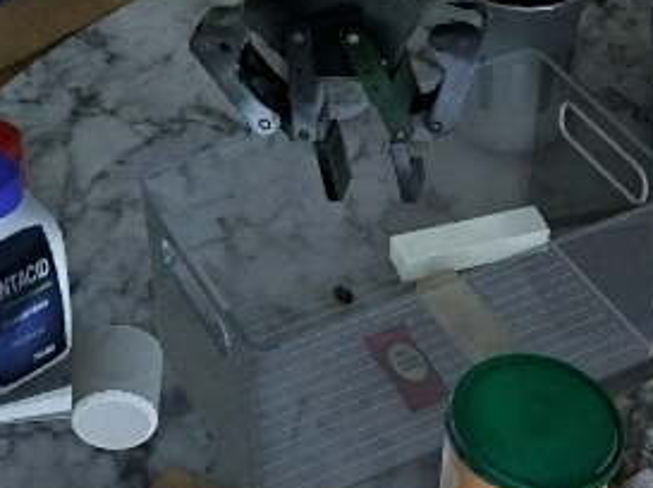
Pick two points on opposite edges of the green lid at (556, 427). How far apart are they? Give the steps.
Real size ≈ 8.6 cm
Endpoints: (452, 427), (624, 427)
Size in pixels = 624 − 452 = 172 px
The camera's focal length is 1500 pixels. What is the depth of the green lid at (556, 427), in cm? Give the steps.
Depth = focal length × real size ÷ size in pixels = 1500 × 8.6 ÷ 172 = 75.0 cm
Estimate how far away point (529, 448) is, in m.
0.719
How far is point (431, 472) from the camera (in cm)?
79.4
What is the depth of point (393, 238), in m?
0.904
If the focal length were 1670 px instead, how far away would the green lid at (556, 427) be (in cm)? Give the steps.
Depth = focal length × real size ÷ size in pixels = 1670 × 8.6 ÷ 172 = 83.5 cm
